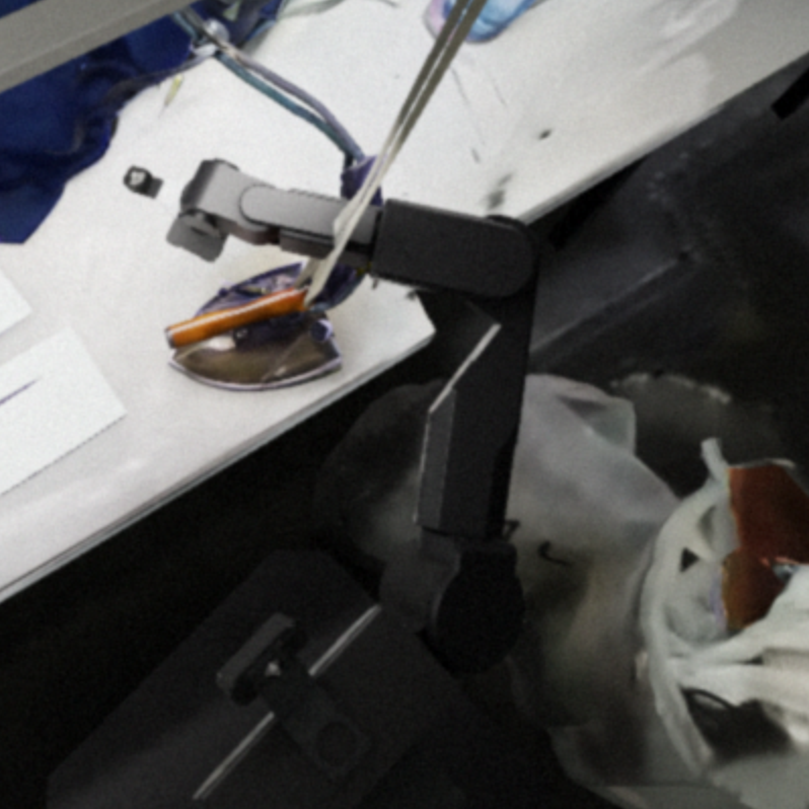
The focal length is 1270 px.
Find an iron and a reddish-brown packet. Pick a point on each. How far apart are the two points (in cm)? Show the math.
Iron: pixel (236, 333), depth ~ 159.8 cm
Reddish-brown packet: pixel (767, 509), depth ~ 182.1 cm
Difference in the image plane ~ 81.1 cm
Depth difference = 182.1 - 159.8 = 22.3 cm
Total distance = sqrt(difference in the image plane**2 + depth difference**2) = sqrt(81.1**2 + 22.3**2) = 84.1 cm
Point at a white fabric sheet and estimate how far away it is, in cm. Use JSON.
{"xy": [23, 432], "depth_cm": 157.3}
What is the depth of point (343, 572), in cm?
204.3
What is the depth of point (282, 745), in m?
1.227
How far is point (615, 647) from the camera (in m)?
1.904
